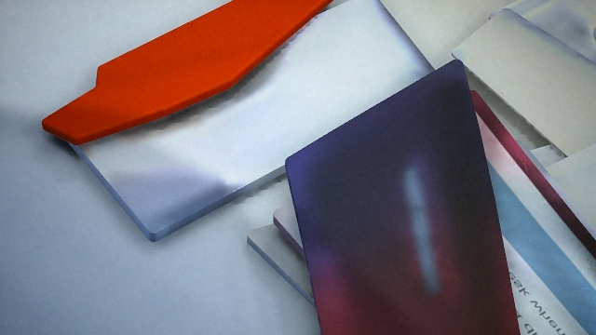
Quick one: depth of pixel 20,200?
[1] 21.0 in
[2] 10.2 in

[1] 21.0 in

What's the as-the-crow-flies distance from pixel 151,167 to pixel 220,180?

0.7 in.

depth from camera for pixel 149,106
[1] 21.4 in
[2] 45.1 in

[1] 21.4 in

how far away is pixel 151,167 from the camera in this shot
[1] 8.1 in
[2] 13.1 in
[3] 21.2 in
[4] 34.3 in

[3] 21.2 in

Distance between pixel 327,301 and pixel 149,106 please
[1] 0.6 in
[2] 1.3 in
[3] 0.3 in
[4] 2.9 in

[4] 2.9 in

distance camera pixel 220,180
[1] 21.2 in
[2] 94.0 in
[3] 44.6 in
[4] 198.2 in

[1] 21.2 in

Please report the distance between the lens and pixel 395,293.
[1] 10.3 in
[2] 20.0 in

[2] 20.0 in

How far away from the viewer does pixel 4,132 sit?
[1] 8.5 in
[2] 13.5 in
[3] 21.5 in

[3] 21.5 in

